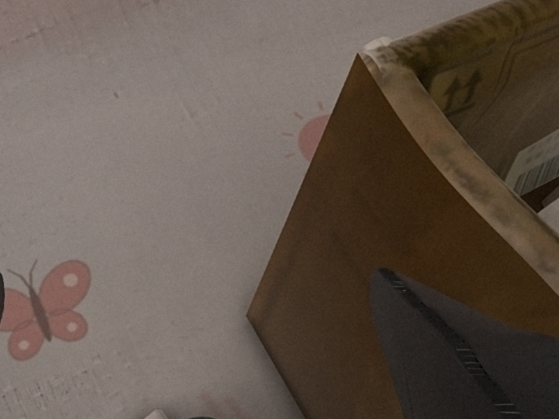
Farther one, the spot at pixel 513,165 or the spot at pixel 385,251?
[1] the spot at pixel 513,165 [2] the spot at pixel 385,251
[1] the spot at pixel 513,165

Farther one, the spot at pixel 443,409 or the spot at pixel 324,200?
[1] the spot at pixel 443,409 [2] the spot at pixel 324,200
[2] the spot at pixel 324,200

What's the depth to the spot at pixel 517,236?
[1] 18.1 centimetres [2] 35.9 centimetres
[1] 18.1 centimetres

